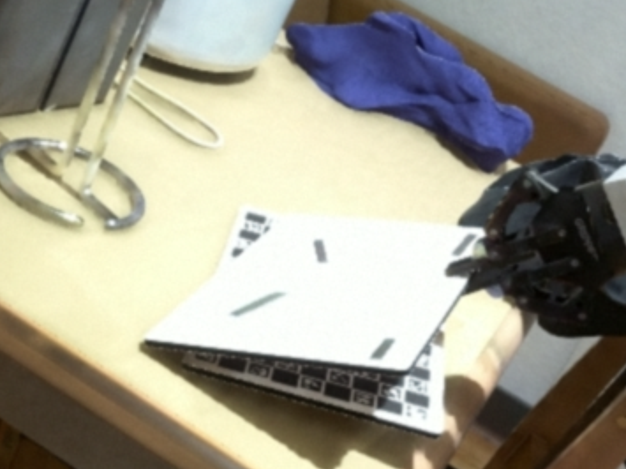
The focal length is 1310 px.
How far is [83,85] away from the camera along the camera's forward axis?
1.24 meters

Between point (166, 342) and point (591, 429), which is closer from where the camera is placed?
point (166, 342)

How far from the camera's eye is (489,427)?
2.64 m

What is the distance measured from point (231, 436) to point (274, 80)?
72.7 cm

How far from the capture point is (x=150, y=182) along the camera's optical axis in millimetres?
1190

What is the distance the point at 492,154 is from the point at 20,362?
2.652 feet

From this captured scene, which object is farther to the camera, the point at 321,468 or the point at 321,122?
the point at 321,122

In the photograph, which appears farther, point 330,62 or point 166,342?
point 330,62

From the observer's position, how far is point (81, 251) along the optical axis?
1036 mm

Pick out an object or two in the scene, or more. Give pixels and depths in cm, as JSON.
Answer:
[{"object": "thin white board", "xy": [307, 284], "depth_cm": 103.8}, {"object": "metal paper towel holder", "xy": [113, 36], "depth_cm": 106.2}, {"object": "crumpled cloth", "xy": [413, 90], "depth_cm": 161.9}]

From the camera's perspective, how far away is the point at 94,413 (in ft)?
2.94

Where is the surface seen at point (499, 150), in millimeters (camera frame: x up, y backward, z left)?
(100, -1558, -222)

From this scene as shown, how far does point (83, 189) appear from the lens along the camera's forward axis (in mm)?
1102

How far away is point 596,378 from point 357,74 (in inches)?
18.27

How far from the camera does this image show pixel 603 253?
0.97 meters

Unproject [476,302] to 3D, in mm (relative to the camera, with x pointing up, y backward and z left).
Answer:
(-66, -1268, -159)

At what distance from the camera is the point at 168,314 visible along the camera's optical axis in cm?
101.0

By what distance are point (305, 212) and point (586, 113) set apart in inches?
45.41
